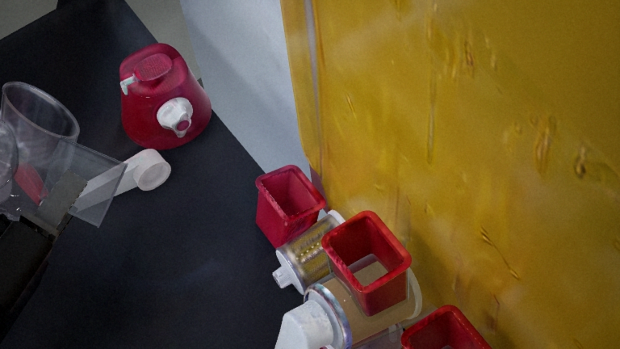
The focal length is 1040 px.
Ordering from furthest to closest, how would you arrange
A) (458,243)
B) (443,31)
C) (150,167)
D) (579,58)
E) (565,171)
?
1. (150,167)
2. (458,243)
3. (443,31)
4. (565,171)
5. (579,58)

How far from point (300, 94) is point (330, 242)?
0.202 metres

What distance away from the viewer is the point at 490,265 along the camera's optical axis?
84.8cm

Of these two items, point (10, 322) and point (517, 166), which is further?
point (10, 322)

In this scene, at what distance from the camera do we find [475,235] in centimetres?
84.1

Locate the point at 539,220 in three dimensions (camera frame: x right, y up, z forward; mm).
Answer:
(160, -32, 723)

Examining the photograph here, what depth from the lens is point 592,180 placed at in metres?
0.630

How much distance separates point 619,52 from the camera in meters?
0.538

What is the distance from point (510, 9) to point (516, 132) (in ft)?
0.343

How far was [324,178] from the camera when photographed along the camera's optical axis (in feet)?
3.737

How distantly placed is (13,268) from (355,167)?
0.337 metres

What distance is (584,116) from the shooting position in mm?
601

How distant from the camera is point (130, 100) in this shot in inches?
48.21

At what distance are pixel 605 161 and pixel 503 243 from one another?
0.671 ft

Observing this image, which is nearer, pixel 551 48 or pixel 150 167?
pixel 551 48

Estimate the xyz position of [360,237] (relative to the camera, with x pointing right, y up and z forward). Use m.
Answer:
(0.046, -0.057, 0.937)

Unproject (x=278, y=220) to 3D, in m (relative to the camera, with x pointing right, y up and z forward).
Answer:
(-0.035, -0.051, 1.138)

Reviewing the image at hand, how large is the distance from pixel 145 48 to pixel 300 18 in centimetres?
36.2

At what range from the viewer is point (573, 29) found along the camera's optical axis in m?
0.563

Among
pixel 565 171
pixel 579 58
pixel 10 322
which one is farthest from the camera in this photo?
pixel 10 322

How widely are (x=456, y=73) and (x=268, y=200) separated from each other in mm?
448

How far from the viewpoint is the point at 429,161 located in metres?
0.844

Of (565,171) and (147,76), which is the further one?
(147,76)
